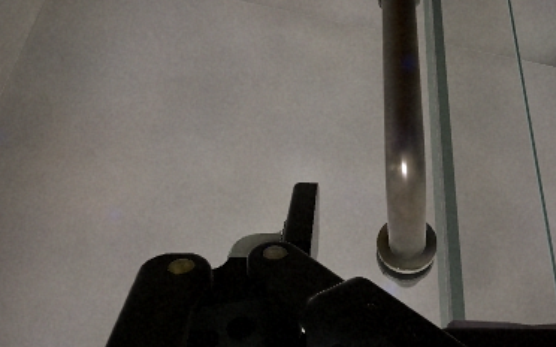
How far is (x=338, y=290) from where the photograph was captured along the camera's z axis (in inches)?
3.78

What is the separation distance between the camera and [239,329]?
116mm

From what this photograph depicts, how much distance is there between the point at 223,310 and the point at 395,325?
39mm

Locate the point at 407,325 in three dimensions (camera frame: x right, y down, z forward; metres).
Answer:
(0.021, 0.024, 0.087)

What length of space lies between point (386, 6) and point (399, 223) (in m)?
0.121

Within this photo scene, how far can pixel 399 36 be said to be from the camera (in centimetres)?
27.5

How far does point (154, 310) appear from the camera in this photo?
0.100 m

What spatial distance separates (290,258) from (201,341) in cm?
2.5

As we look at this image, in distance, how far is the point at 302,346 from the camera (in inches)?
4.83

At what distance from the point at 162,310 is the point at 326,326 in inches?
1.16

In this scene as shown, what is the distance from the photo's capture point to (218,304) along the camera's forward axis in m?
0.112

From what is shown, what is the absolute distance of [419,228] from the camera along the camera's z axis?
0.250m

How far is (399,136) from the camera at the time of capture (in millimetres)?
245

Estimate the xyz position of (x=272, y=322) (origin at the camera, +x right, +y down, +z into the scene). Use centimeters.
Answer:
(-0.1, 3.1, 11.7)

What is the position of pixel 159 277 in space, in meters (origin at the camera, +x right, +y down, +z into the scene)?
(-0.022, 0.020, 0.110)

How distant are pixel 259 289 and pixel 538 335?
55 millimetres

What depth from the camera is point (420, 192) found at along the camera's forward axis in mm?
243
